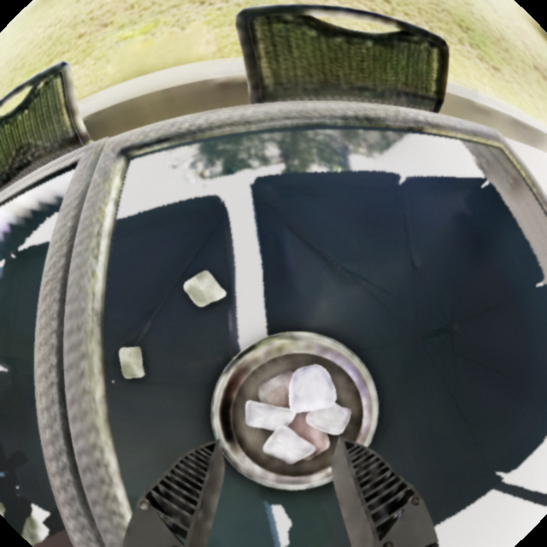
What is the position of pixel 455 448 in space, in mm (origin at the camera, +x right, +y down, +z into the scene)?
(160, 153, 140)

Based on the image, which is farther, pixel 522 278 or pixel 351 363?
pixel 522 278

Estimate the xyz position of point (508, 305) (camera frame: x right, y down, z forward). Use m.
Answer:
(0.263, 0.036, 0.191)

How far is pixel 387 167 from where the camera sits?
0.263 metres

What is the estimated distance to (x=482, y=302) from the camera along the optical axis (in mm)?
194

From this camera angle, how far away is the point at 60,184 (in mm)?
267

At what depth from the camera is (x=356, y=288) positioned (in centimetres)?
20.2

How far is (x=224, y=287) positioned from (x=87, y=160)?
301 millimetres

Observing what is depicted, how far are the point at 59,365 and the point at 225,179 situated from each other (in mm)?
254

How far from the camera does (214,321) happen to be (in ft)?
0.626

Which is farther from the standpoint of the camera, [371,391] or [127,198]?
[127,198]

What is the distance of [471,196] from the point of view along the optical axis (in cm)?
25.2

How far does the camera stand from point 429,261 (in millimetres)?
212

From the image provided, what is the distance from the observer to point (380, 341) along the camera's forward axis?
183 mm

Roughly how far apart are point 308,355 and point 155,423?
0.435 feet

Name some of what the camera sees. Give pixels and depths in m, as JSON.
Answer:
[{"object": "small dish", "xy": [332, 358], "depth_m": 0.159}, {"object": "pinkish slab", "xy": [279, 386], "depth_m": 0.163}]

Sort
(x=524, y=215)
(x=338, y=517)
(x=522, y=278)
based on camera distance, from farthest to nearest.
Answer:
(x=524, y=215), (x=522, y=278), (x=338, y=517)

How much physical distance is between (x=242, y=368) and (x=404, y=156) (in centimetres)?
31.2
